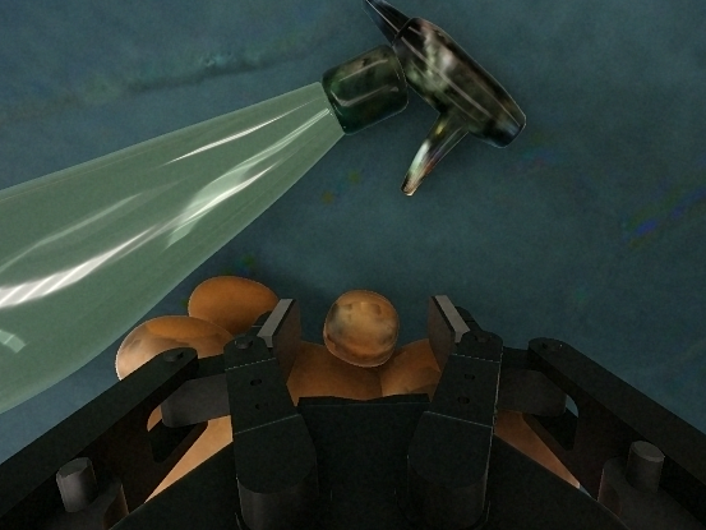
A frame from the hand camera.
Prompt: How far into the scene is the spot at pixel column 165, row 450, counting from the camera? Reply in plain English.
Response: Depth: 0.097 m.

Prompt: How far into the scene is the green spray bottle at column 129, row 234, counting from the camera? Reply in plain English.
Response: Depth: 0.140 m.

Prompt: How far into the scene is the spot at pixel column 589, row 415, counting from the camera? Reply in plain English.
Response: Depth: 0.080 m.

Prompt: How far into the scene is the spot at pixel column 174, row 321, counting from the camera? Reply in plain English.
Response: Depth: 0.143 m.

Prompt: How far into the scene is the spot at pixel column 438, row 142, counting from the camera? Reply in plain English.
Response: Depth: 0.159 m.

